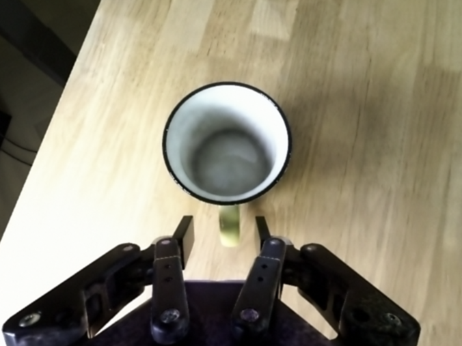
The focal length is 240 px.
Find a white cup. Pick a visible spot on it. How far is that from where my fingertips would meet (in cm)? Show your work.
Where the fingertips would meet: pixel (224, 228), depth ≈ 18.0 cm
White cup: pixel (225, 129), depth ≈ 25.7 cm
Forward = object depth − fingertip depth = 25.7 − 18.0 = 7.7 cm
Right of the fingertips ≈ -0.3 cm
Down from the fingertips ≈ -8.9 cm
Straight-line distance = √(forward² + right² + down²) = √(7.7² + (-0.3)² + (-8.9)²) = 11.8 cm
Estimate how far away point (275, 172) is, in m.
0.180
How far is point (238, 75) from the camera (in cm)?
28.3
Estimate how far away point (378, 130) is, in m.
0.270
